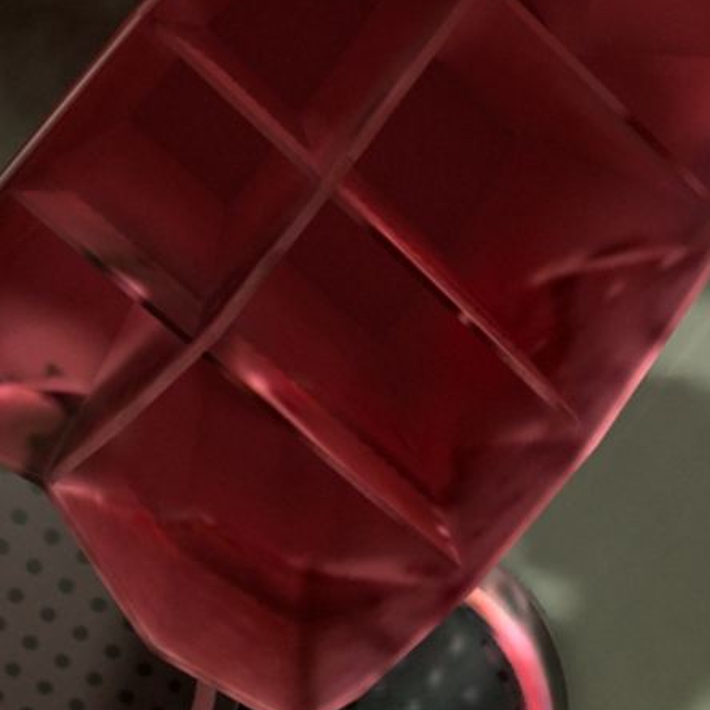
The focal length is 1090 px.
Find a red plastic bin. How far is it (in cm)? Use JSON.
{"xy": [203, 370], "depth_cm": 38.4}
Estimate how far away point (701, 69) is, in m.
0.275
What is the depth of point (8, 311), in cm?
30.8
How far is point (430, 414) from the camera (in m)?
0.326
